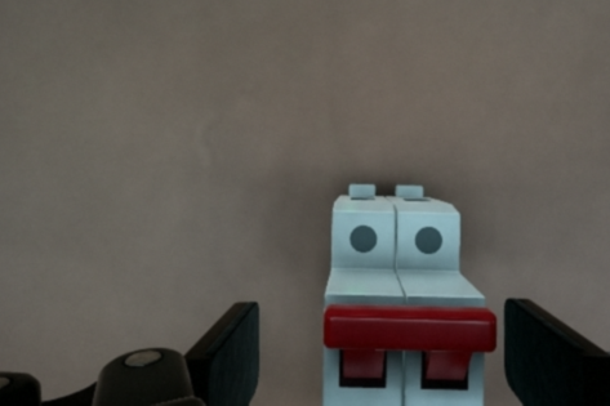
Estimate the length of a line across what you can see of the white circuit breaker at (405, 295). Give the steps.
Actual size ≈ 3.5 cm
Edge pixels: (325, 295), (483, 295)
Size in the image = 483 - 325 = 158 px
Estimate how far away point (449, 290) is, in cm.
9.5
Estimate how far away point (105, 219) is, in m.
0.164
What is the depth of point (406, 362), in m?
0.091
